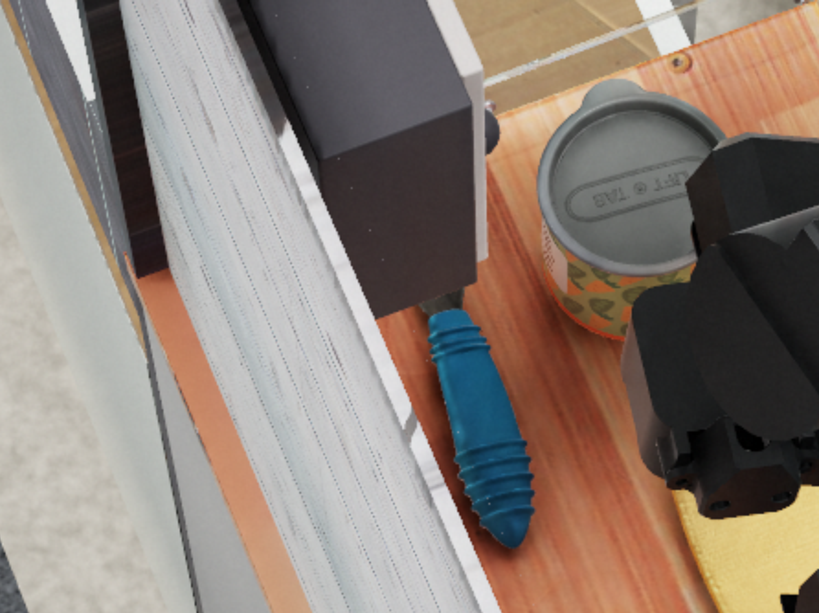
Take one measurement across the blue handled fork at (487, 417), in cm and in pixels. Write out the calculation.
Actual span ≈ 2.2 cm
Edge pixels: (451, 427), (513, 411)
Span in the image = √((513 − 451)² + (427 − 411)²) = 64 px
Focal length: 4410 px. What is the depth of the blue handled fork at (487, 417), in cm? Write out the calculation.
Distance from the camera = focal length × actual span ÷ span in the image = 4410 × 2.2 ÷ 64 = 151.6 cm
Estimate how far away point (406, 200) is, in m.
1.089
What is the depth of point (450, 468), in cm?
146.2
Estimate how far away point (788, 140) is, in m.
1.331
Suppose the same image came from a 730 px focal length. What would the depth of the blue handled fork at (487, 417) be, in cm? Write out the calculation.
Distance from the camera = focal length × actual span ÷ span in the image = 730 × 2.2 ÷ 64 = 25.1 cm
